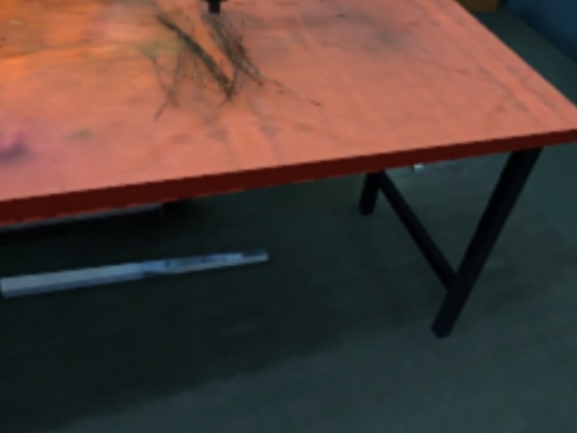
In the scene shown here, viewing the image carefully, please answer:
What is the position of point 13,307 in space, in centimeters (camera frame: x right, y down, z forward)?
(-64.9, 22.7, 146.9)

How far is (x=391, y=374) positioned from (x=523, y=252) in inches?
28.06

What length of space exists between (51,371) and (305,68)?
3.006ft

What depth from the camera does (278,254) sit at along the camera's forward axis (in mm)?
1653

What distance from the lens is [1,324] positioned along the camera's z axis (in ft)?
4.700

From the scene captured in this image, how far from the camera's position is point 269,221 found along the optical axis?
1.755 m

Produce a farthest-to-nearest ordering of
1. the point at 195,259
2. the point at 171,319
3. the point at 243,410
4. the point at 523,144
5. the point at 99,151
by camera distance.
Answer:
1. the point at 195,259
2. the point at 171,319
3. the point at 243,410
4. the point at 523,144
5. the point at 99,151

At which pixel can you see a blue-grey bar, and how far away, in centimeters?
(104, 276), 152.3 centimeters

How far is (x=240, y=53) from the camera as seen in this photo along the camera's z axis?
0.974 metres

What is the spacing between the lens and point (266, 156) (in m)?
0.771

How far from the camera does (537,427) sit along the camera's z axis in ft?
4.184

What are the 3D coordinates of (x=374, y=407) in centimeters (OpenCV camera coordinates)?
(22.4, 47.6, 130.2)

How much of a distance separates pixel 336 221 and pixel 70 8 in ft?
3.270

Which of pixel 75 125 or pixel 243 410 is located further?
pixel 243 410

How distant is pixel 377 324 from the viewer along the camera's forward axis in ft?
4.875

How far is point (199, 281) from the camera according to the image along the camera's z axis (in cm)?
156.2

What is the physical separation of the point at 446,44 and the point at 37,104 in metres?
0.760

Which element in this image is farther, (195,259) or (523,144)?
(195,259)
